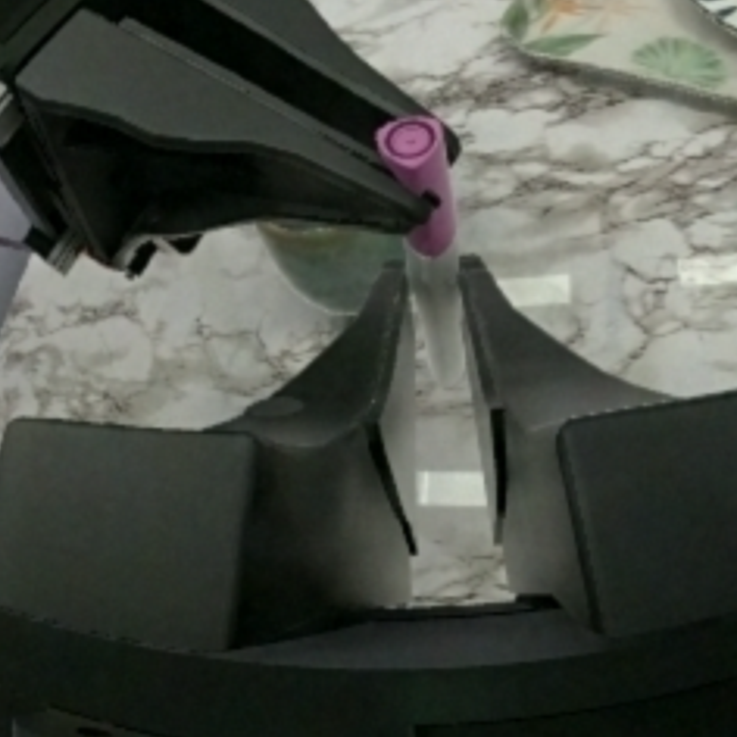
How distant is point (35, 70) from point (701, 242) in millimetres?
314

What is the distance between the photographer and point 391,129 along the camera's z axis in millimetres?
100

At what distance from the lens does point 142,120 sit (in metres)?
0.091

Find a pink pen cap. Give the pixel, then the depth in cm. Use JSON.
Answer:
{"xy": [410, 163], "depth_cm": 9.5}

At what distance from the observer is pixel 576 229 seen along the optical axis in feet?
1.038

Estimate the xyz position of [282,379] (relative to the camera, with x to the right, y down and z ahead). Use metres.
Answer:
(-0.051, 0.007, 0.354)

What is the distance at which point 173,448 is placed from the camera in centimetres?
3.7

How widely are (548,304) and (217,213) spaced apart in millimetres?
219

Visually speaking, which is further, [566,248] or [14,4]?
[566,248]

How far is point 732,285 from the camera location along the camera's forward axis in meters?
0.268

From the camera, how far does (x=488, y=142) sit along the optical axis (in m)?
0.363

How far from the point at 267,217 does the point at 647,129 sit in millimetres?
300

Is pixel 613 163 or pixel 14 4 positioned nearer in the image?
pixel 14 4

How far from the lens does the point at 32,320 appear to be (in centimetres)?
47.5

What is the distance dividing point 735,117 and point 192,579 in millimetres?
395

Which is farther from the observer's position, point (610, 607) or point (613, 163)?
point (613, 163)

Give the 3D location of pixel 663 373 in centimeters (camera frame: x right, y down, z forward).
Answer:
(14.5, 0.8, 27.0)

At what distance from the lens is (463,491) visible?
290 millimetres
